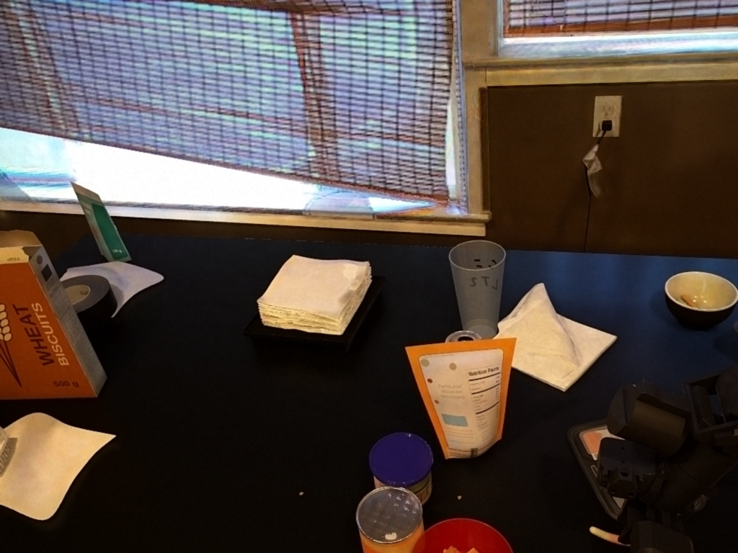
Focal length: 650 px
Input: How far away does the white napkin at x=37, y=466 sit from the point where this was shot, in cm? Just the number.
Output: 104.5
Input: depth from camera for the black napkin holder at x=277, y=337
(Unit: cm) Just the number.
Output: 119.2
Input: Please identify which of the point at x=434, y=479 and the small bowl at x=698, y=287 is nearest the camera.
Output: point at x=434, y=479
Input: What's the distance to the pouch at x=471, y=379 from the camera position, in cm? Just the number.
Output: 89.2
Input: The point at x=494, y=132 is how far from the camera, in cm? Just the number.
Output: 189.7
